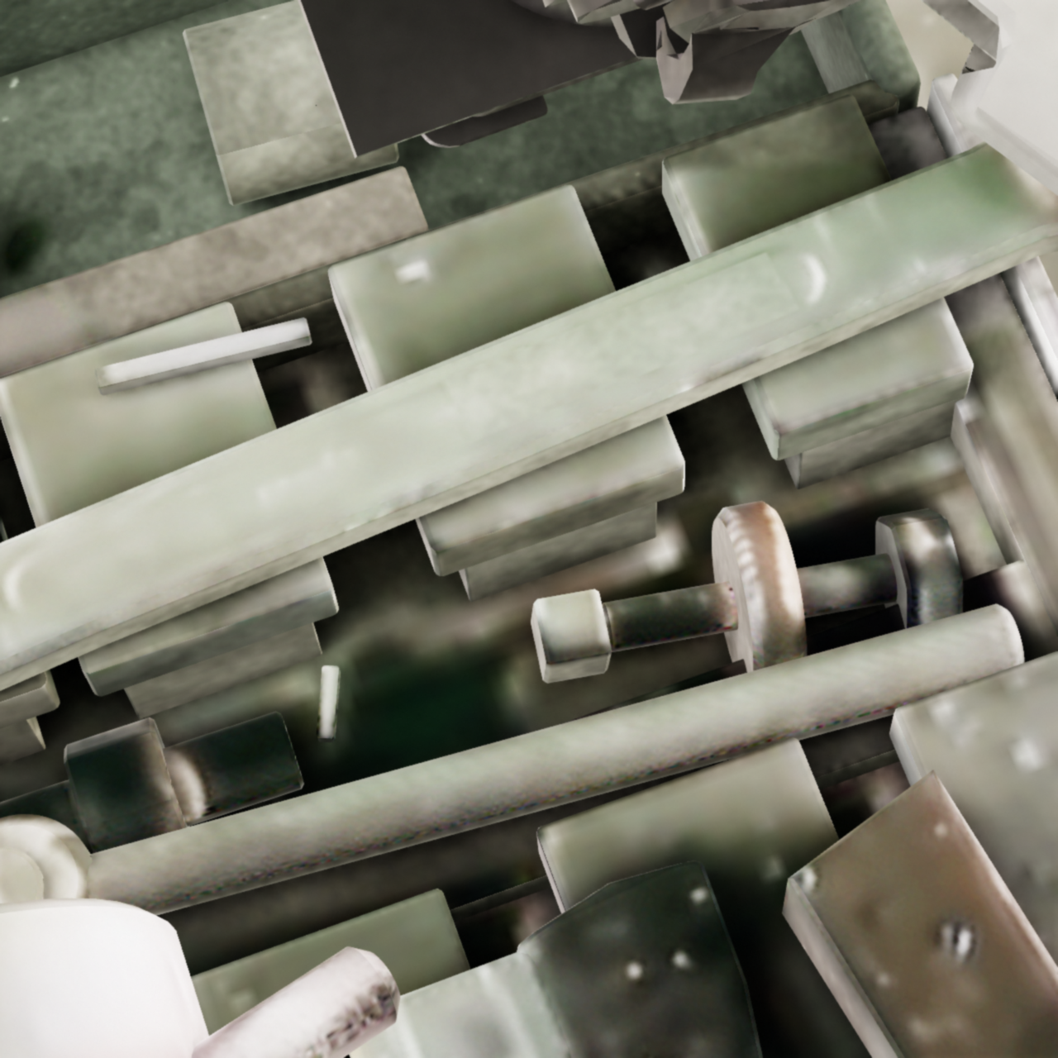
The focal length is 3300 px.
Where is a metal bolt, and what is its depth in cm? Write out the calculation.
Position in the image: (740, 607)
Endpoints: (535, 645), (950, 530)
Span in pixels = sqrt((950 - 535)^2 + (645 - 530)^2) = 431 px
Real span ≈ 7.3 cm
Distance = focal length * real span / span in pixels = 3300 * 7.3 / 431 = 55.9 cm
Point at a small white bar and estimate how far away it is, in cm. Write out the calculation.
Position in the image: (332, 674)
Endpoints: (325, 742), (331, 665)
Span in pixels = sqrt((331 - 325)^2 + (742 - 665)^2) = 77 px
Real span ≈ 1.4 cm
Distance = focal length * real span / span in pixels = 3300 * 1.4 / 77 = 60.0 cm
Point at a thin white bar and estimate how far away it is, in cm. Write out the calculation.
Position in the image: (222, 354)
Endpoints: (96, 382), (308, 330)
Span in pixels = sqrt((308 - 96)^2 + (382 - 330)^2) = 218 px
Real span ≈ 3.7 cm
Distance = focal length * real span / span in pixels = 3300 * 3.7 / 218 = 56.0 cm
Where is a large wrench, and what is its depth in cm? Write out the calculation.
Position in the image: (90, 561)
Endpoints: (487, 343), (539, 467)
Span in pixels = sqrt((539 - 487)^2 + (467 - 343)^2) = 134 px
Real span ≈ 2.3 cm
Distance = focal length * real span / span in pixels = 3300 * 2.3 / 134 = 56.6 cm
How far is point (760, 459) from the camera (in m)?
0.592
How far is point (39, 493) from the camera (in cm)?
56.0
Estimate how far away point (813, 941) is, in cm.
51.6
